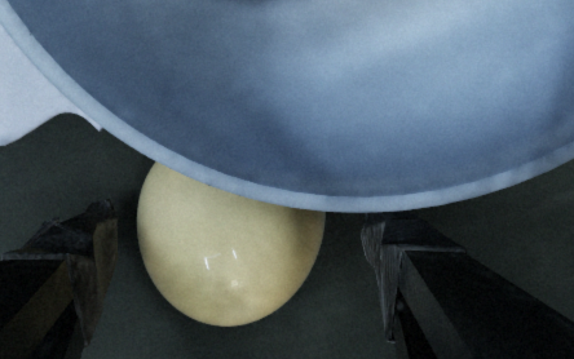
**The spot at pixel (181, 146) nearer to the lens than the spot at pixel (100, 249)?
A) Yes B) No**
A

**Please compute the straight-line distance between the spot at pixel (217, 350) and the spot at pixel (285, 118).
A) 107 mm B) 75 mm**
B

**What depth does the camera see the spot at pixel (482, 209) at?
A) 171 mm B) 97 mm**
A

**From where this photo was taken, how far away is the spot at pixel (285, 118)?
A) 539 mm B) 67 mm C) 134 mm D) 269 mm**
C

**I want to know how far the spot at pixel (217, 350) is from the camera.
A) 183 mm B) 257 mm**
A

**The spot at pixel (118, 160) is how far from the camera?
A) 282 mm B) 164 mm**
B

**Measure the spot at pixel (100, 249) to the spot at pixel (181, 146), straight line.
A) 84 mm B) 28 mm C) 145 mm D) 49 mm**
D

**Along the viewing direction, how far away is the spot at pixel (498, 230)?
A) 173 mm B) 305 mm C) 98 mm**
A

